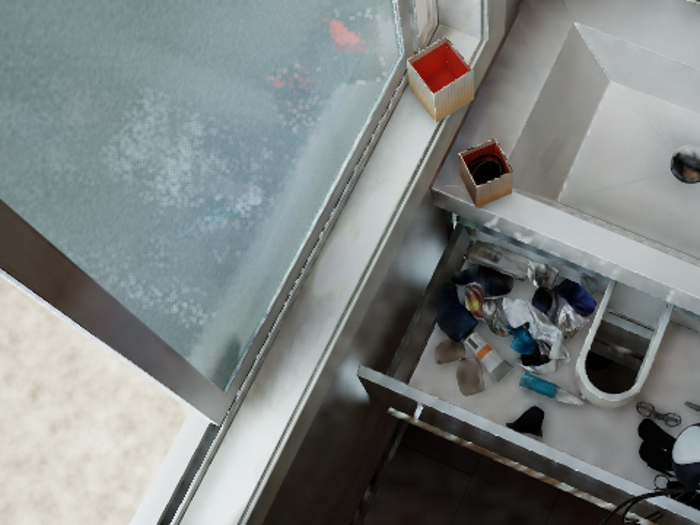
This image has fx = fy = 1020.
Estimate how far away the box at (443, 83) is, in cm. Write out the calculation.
Physical span ≈ 10.3 cm
Endpoints: (422, 50), (459, 107)
Span in the image = √((459 − 422)² + (107 − 50)²) = 68 px
Depth = focal length × physical span ÷ span in the image = 1020 × 10.3 ÷ 68 = 154.5 cm
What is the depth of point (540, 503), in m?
2.34
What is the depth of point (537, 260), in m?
1.83
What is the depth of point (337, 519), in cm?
207.4
